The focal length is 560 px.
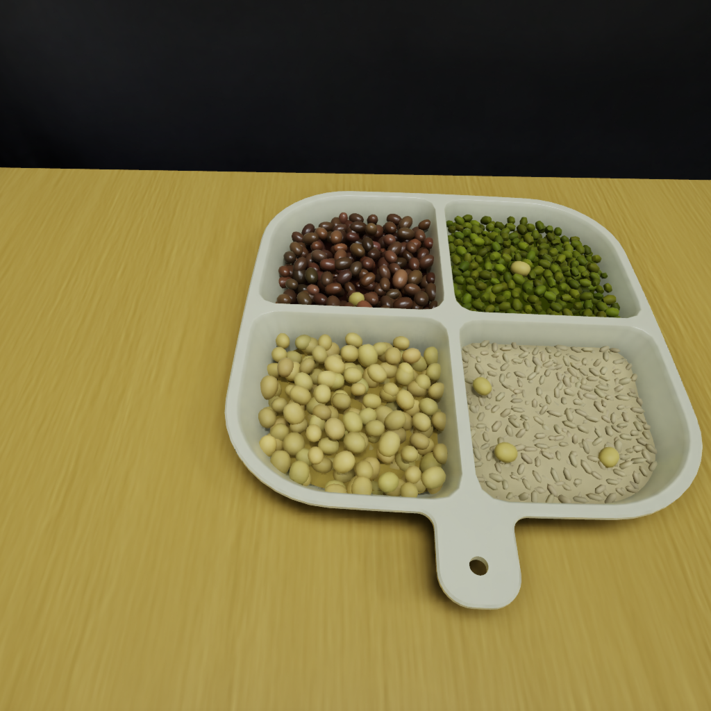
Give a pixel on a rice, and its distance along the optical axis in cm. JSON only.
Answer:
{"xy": [557, 425], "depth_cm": 19.9}

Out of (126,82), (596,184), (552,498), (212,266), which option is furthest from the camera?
(126,82)

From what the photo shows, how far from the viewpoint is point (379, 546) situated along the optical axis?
0.184 m

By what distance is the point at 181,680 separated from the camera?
0.519ft

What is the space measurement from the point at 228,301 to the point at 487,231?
12.5 cm

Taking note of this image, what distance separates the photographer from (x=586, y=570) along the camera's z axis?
0.181 metres

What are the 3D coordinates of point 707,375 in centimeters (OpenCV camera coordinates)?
(14.7, 0.9, 23.5)

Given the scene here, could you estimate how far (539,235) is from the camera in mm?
268

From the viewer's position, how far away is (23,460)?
20.1 centimetres

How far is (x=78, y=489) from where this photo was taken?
19.5 cm

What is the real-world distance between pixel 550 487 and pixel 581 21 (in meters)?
0.337

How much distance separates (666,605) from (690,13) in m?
0.385

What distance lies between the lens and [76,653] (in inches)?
6.37

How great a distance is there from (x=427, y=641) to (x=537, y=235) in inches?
7.29

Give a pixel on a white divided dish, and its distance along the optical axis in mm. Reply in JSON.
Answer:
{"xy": [489, 536], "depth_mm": 163}

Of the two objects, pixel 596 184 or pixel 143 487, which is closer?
pixel 143 487

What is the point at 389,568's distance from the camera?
0.180 meters

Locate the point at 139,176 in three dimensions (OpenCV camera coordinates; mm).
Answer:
(-123, -102, 319)

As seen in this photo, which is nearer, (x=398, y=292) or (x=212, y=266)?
(x=398, y=292)
